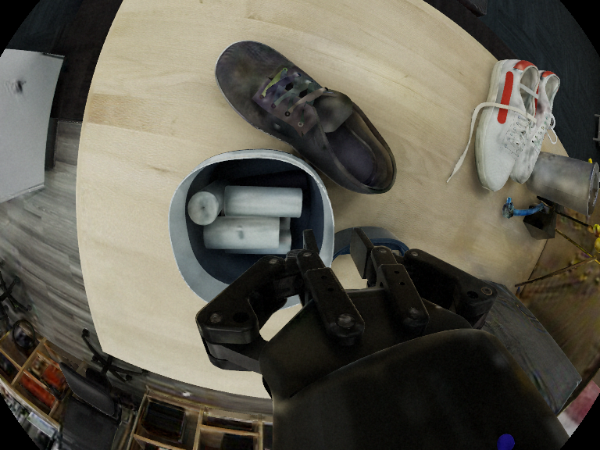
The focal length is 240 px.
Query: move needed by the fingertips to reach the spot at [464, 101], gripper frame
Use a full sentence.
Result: Go 23.2 cm to the right, 15.3 cm up and 14.1 cm forward.
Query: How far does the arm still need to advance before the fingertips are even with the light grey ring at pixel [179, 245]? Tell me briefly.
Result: 1.0 cm along the approach axis.
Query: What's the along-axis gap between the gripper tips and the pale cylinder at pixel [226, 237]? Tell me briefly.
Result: Estimated 5.9 cm.
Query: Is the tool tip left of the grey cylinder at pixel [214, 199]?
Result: No
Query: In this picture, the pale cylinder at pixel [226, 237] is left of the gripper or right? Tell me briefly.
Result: From what I can see, left.
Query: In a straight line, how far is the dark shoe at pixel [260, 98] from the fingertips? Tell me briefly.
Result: 14.8 cm in a straight line.
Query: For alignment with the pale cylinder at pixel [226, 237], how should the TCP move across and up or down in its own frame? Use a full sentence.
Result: Move the gripper 9.5 cm to the left and 2.3 cm down.
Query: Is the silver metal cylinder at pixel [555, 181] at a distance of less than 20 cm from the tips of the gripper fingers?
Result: No
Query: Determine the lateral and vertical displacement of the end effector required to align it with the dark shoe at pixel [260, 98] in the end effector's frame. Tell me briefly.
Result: You'd move 5.7 cm to the left and 11.3 cm up.
